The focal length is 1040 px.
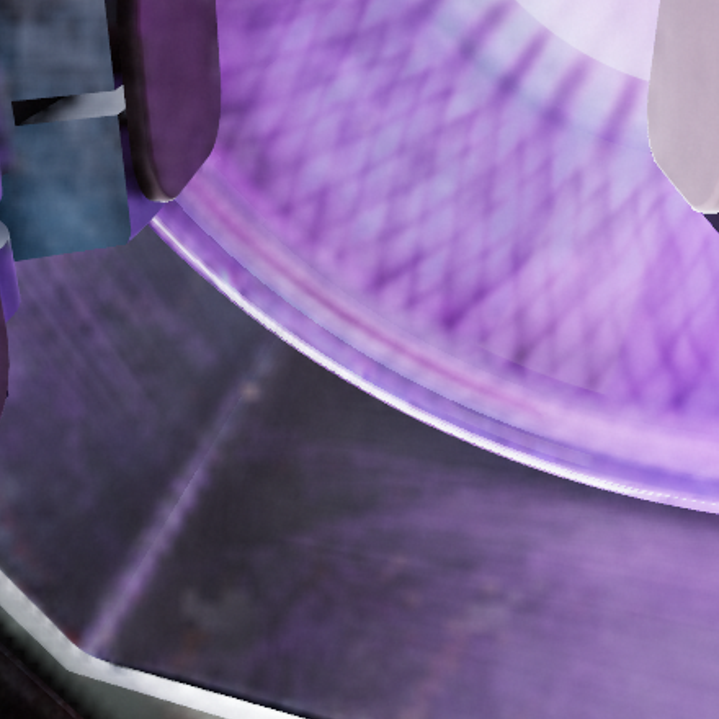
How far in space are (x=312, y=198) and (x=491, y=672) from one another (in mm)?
159

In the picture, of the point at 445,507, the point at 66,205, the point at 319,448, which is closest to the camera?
the point at 66,205

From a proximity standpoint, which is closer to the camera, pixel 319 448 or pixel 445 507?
pixel 445 507

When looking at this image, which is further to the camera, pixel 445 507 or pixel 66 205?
pixel 445 507

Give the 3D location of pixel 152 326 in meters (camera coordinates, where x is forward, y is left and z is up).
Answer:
(0.397, 0.078, 0.013)

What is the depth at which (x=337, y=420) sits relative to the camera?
42.2 centimetres

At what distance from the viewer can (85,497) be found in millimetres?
378

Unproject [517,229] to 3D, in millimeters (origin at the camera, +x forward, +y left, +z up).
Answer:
(344, -53, 43)

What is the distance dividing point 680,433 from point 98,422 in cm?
20.1

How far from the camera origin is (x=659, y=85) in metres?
0.14

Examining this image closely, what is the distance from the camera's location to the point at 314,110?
32.5 cm

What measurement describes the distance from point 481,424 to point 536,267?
55 mm

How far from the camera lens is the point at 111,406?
38.3 centimetres

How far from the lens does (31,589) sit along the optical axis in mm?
361

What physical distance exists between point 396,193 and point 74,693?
9.98 inches

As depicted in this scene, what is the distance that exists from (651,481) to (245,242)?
14.9cm

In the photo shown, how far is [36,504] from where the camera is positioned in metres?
0.36

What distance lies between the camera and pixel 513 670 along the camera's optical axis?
32.7 centimetres

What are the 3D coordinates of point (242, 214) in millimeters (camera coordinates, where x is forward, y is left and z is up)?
(322, 36, 45)

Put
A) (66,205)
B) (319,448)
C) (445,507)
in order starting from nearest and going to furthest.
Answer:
1. (66,205)
2. (445,507)
3. (319,448)

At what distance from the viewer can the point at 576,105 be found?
13.65 inches

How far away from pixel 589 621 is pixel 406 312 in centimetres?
11.3
